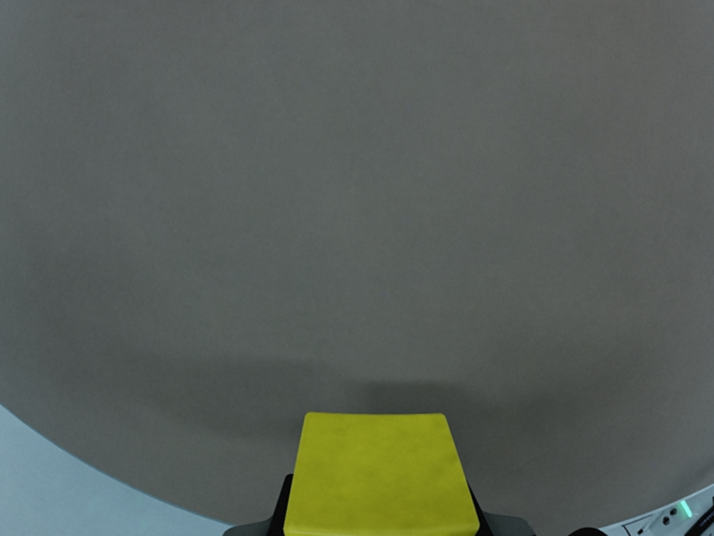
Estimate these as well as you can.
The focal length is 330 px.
(1) farther from camera: point (645, 56) than point (31, 227)? Write 1 for yes and 0 for no.
Solution: 0
(2) What's the camera's distance to point (179, 107) (inches)? No need to be exact.
Solution: 5 inches
(3) Is point (372, 245) in excess of 2.6 inches from the lens? Write 1 for yes and 0 for no.
Solution: 1
(4) How far is point (61, 323) located from point (10, 304) (inches)? No need to be exact.
Solution: 3 inches
(5) What's the distance from my viewpoint to point (35, 333) (inches)? No need to be exact.
Solution: 6 inches
(6) How far is point (645, 56) to point (179, 107) (inches)? No need to be exact.
Solution: 10 inches
